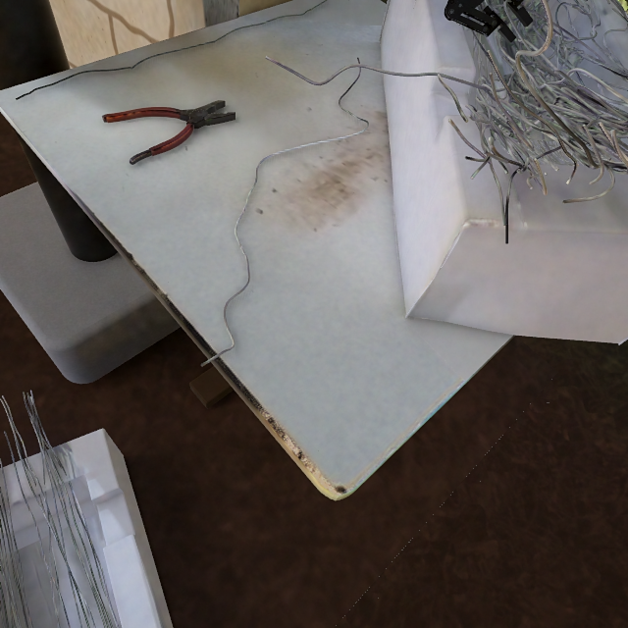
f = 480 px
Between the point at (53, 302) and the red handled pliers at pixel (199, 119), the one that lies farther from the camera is the point at (53, 302).
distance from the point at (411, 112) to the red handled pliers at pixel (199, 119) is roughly 12.7in
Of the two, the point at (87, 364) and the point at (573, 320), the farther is the point at (87, 364).
